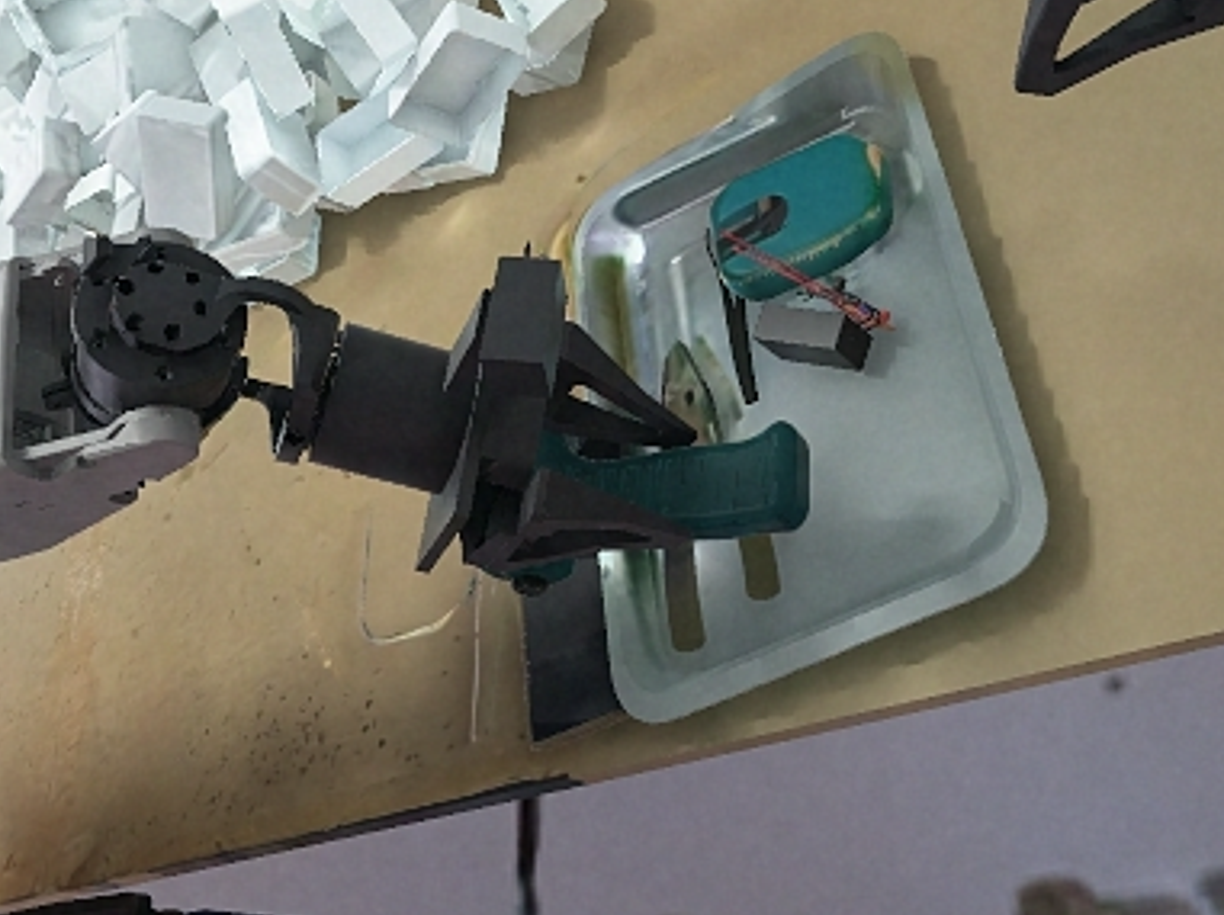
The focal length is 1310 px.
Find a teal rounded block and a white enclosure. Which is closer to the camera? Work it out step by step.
Teal rounded block: pixel (846, 200), depth ≈ 63.8 cm
White enclosure: pixel (287, 162), depth ≈ 83.2 cm
Comparison: 63.8 < 83.2
Closer: teal rounded block
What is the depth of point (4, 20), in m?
1.13
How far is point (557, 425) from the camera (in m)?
0.57
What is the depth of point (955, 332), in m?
0.59
